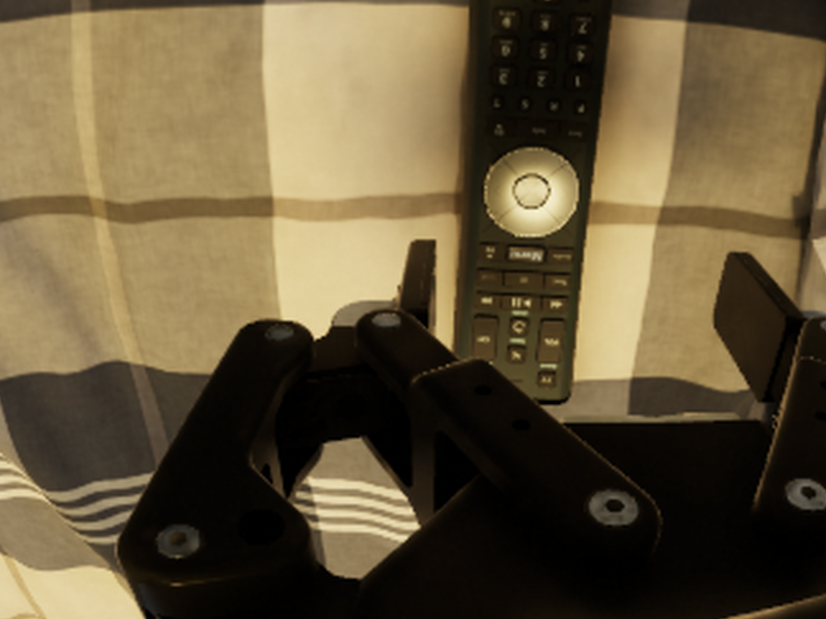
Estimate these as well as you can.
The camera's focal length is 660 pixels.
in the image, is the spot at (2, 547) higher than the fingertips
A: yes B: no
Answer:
B: no
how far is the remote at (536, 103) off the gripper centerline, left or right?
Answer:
left 5 millimeters
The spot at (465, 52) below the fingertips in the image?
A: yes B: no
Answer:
B: no
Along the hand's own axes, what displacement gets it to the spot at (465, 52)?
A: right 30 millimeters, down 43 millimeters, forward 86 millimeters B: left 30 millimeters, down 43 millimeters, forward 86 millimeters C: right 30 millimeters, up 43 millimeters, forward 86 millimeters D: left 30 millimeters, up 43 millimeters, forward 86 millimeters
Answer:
D: left 30 millimeters, up 43 millimeters, forward 86 millimeters
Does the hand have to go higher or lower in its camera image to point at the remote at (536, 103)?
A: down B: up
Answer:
B: up
